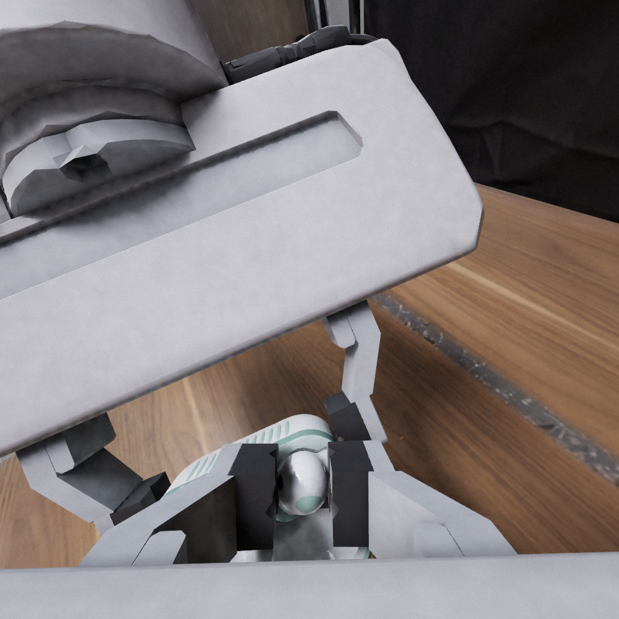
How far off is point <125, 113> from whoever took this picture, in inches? 2.9 inches
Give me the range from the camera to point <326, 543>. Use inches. 3.4 inches
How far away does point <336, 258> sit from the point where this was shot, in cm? 8.6 centimetres
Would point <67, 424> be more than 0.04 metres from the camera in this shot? yes
